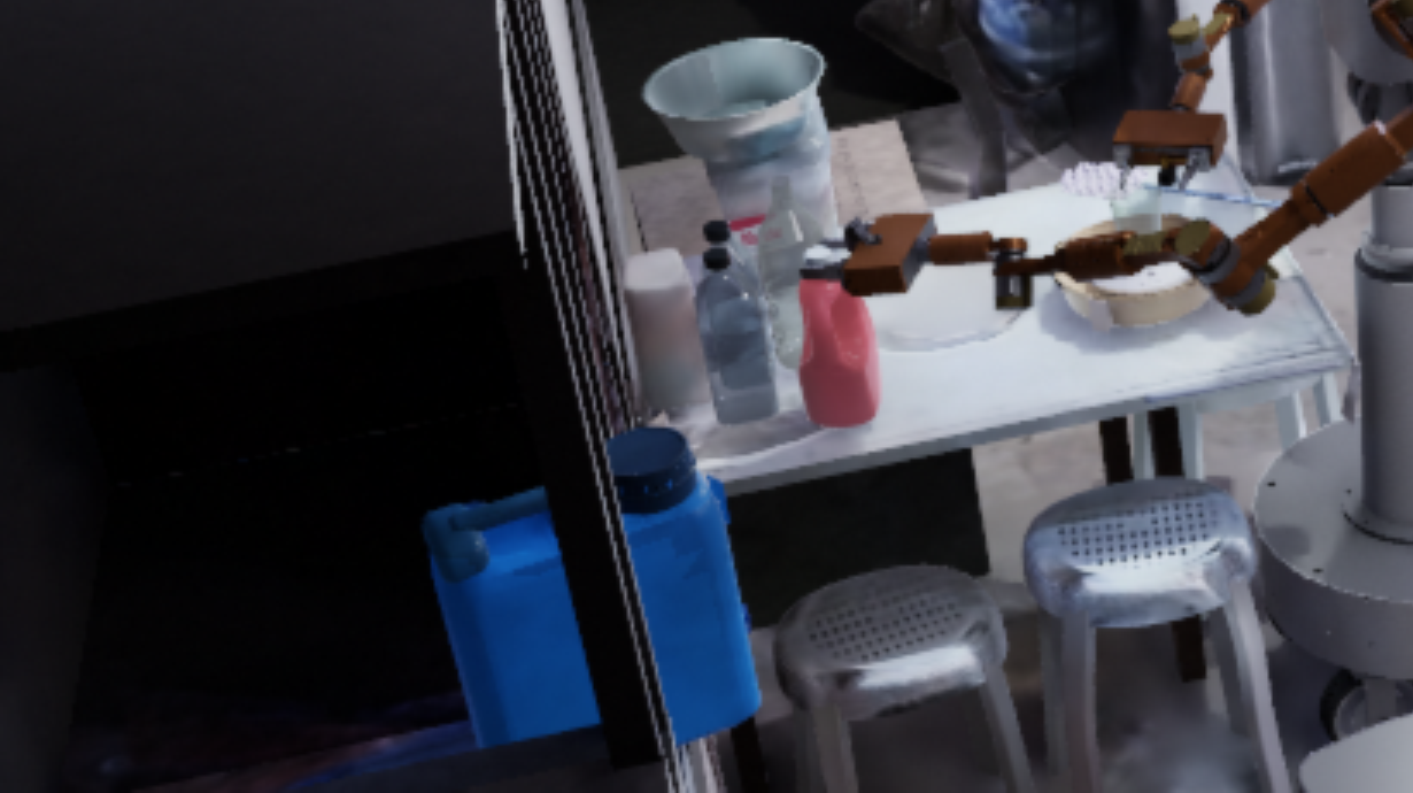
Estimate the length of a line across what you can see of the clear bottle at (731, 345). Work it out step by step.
Actual span ≈ 9.3 cm
Edges: (703, 352), (768, 338)
Span in the image = √((768 − 703)² + (352 − 338)²) = 66 px
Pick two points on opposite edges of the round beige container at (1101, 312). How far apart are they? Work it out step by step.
Actual span ≈ 18.3 cm
Edges: (1068, 301), (1195, 307)
Span in the image = √((1195 − 1068)² + (307 − 301)²) = 127 px
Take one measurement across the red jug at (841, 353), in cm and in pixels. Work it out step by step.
Actual span ≈ 10.5 cm
Edges: (803, 353), (878, 353)
Span in the image = 878 − 803 = 75 px
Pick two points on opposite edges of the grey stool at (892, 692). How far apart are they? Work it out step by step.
Actual span ≈ 30.2 cm
Edges: (792, 711), (1002, 672)
Span in the image = √((1002 − 792)² + (711 − 672)²) = 214 px
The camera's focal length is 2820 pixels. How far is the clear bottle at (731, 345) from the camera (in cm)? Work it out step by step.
Depth = focal length × actual span ÷ span in the image = 2820 × 9.3 ÷ 66 = 397.4 cm
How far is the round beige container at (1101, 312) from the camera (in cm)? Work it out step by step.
Depth = focal length × actual span ÷ span in the image = 2820 × 18.3 ÷ 127 = 406.3 cm
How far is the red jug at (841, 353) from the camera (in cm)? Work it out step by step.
Depth = focal length × actual span ÷ span in the image = 2820 × 10.5 ÷ 75 = 394.8 cm
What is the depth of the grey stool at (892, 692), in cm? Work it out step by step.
Depth = focal length × actual span ÷ span in the image = 2820 × 30.2 ÷ 214 = 398.0 cm
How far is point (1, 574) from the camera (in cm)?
322.7
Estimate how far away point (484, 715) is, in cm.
288.1
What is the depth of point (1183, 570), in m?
3.92
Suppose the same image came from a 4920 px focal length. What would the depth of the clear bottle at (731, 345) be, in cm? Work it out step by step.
Depth = focal length × actual span ÷ span in the image = 4920 × 9.3 ÷ 66 = 693.3 cm
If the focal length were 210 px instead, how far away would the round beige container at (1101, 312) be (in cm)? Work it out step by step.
Depth = focal length × actual span ÷ span in the image = 210 × 18.3 ÷ 127 = 30.3 cm
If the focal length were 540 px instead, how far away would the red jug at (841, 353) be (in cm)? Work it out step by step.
Depth = focal length × actual span ÷ span in the image = 540 × 10.5 ÷ 75 = 75.6 cm
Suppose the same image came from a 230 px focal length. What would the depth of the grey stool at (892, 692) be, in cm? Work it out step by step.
Depth = focal length × actual span ÷ span in the image = 230 × 30.2 ÷ 214 = 32.5 cm
